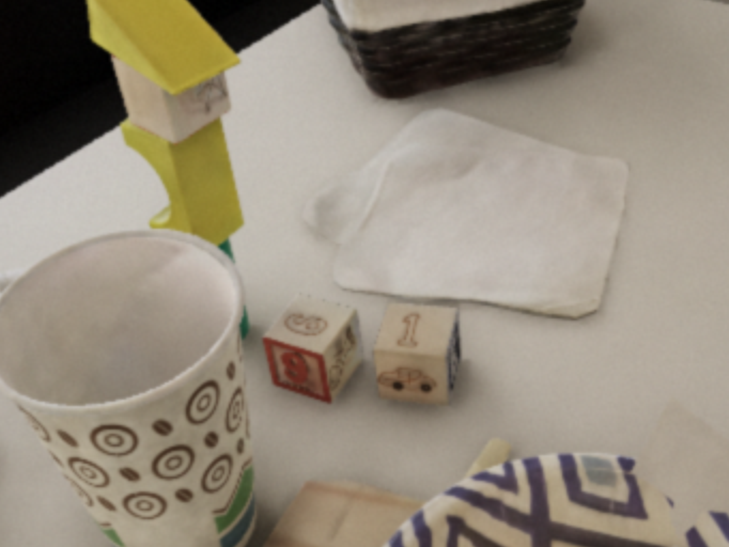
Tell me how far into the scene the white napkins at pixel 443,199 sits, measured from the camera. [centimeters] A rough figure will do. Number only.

55

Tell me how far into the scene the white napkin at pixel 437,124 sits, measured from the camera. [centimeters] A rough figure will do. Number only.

61

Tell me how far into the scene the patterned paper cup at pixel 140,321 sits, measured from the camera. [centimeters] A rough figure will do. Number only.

39

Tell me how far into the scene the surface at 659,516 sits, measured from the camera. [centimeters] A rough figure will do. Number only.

37

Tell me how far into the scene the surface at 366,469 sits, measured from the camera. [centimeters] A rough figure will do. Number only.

43

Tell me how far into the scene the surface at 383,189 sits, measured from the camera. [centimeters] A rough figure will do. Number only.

57

